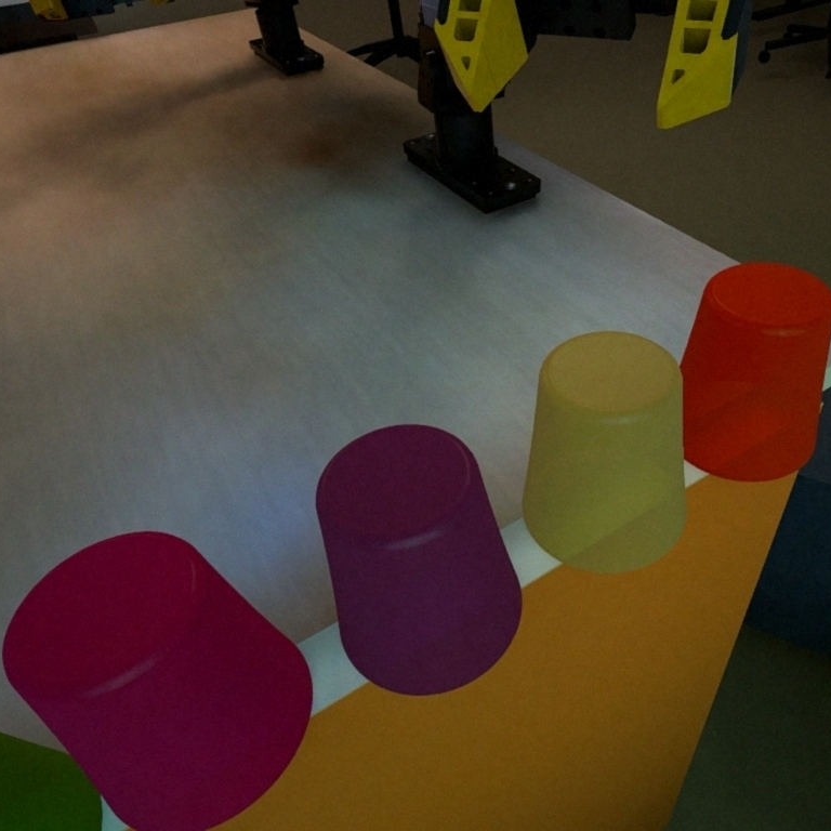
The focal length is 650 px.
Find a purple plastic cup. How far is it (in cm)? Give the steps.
Position in the image: (422, 638)
Edge pixels: (395, 425), (445, 692)
Size in the image = √((445 − 395)² + (692 − 425)²) = 272 px
Physical size ≈ 10.4 cm
Distance from the camera = focal length × physical size ÷ size in the image = 650 × 10.4 ÷ 272 = 24.9 cm
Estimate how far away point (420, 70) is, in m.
0.644
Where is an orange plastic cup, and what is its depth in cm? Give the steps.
Position in the image: (752, 391)
Edge pixels: (735, 480), (769, 263)
Size in the image = √((769 − 735)² + (480 − 263)²) = 220 px
Physical size ≈ 10.4 cm
Distance from the camera = focal length × physical size ÷ size in the image = 650 × 10.4 ÷ 220 = 30.7 cm
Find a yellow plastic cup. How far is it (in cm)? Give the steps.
Position in the image: (606, 511)
Edge pixels: (604, 331), (604, 573)
Size in the image = 573 − 331 = 242 px
Physical size ≈ 10.4 cm
Distance from the camera = focal length × physical size ÷ size in the image = 650 × 10.4 ÷ 242 = 27.9 cm
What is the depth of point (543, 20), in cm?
33.8
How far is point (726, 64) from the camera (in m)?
0.263
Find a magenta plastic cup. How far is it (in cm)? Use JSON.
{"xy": [166, 722], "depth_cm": 19.0}
